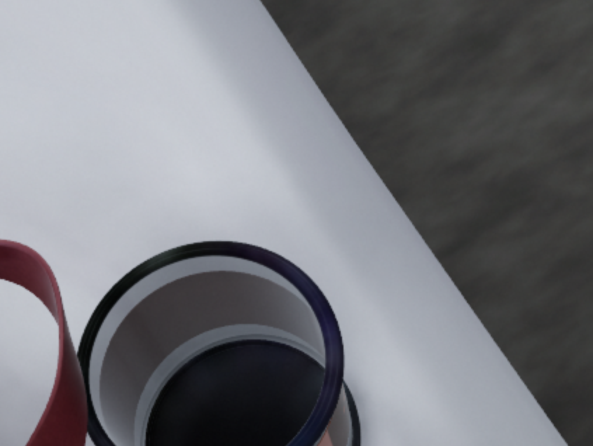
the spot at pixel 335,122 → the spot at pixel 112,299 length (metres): 0.191
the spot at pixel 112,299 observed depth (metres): 0.617
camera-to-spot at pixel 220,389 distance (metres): 0.703
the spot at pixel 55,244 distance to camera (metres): 0.740
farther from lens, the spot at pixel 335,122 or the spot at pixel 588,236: spot at pixel 588,236
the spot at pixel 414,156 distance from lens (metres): 1.524
